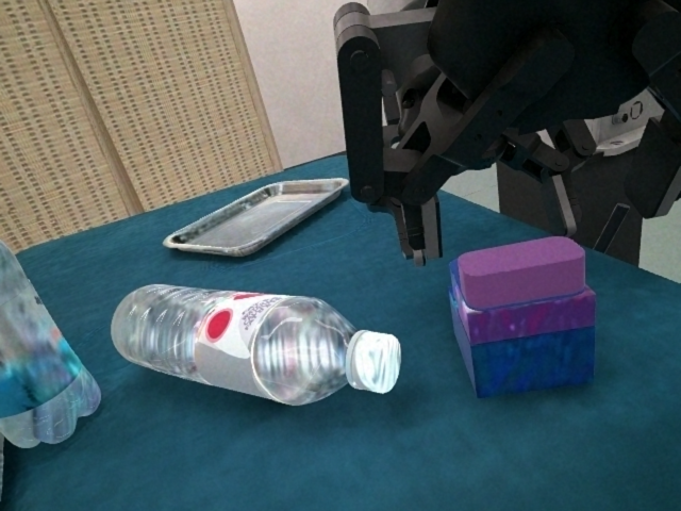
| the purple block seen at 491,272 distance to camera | 202mm |
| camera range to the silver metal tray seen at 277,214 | 629mm |
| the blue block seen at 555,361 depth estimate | 219mm |
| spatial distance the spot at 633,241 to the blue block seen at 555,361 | 514mm |
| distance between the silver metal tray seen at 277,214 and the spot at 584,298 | 485mm |
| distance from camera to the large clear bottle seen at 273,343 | 226mm |
